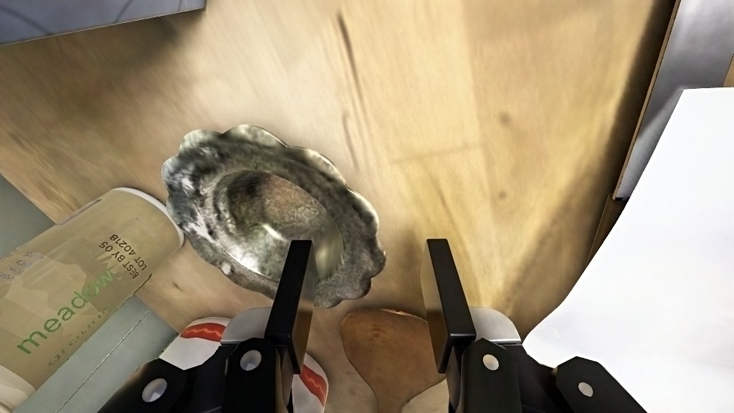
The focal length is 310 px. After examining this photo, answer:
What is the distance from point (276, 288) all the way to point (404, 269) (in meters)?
0.063

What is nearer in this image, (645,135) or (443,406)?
(645,135)

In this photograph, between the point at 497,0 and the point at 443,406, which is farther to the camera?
the point at 443,406

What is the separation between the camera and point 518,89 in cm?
9.2

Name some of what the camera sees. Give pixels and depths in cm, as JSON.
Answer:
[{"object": "metal dish", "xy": [239, 177], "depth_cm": 12.4}]

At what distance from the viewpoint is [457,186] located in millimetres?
116

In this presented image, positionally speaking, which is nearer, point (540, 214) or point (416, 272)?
point (540, 214)

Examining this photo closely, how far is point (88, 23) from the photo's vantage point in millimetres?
66

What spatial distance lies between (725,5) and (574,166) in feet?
0.155

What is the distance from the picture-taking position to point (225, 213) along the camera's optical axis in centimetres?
13.5

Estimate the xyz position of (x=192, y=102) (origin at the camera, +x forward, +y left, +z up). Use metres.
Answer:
(0.122, 0.070, 0.041)

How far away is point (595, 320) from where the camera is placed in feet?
0.389

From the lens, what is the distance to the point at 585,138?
0.095 metres

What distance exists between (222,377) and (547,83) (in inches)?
4.58

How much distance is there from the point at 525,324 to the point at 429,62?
0.135 m

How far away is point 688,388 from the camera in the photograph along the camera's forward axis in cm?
14.1

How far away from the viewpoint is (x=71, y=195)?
0.596 feet

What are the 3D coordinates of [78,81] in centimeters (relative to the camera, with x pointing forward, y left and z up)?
(12.9, 12.2, 5.3)
